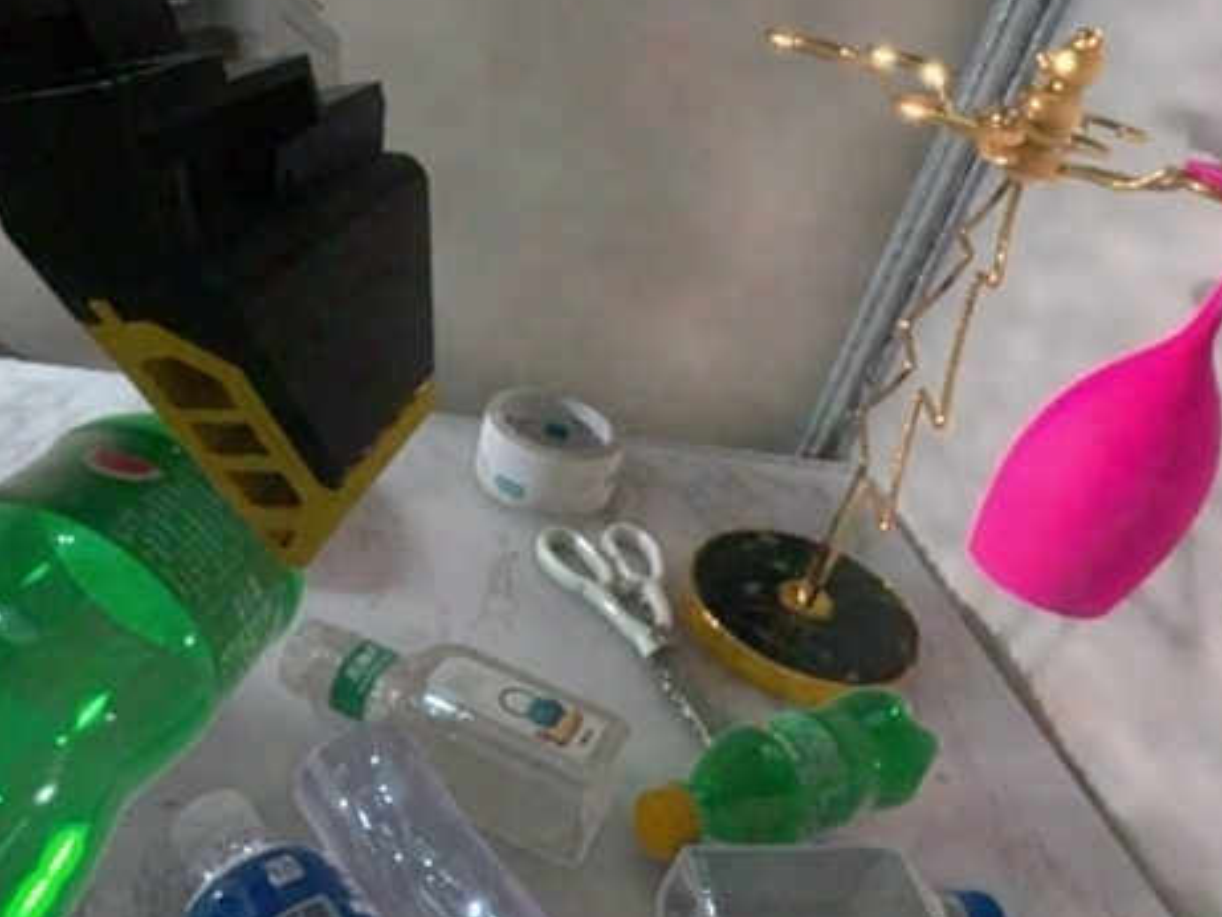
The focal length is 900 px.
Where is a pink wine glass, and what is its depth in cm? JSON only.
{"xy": [1048, 544], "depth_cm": 37.4}
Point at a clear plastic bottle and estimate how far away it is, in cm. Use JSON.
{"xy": [459, 695], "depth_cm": 39.0}
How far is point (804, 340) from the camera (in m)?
0.775
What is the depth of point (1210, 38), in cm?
49.7
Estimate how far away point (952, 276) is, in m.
0.464
